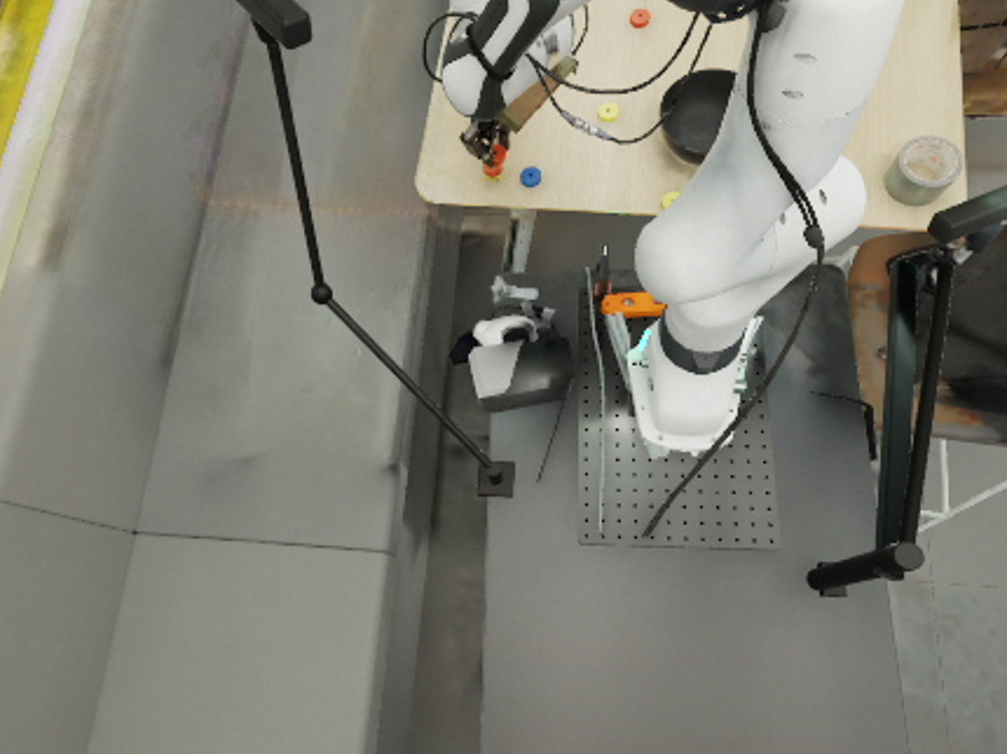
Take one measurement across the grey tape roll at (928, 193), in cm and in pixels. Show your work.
True size ≈ 9.4 cm
Opposite edges: (898, 152), (947, 189)
Size in the image = √((947 - 898)² + (189 - 152)²) = 61 px
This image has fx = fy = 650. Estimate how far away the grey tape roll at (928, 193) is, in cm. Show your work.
Depth = focal length × true size / size in the image = 650 × 9.4 / 61 = 100.2 cm
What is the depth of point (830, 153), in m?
0.579
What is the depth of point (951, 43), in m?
1.126
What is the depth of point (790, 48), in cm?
50.2
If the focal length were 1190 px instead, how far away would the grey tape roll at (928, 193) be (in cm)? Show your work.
Depth = focal length × true size / size in the image = 1190 × 9.4 / 61 = 183.4 cm
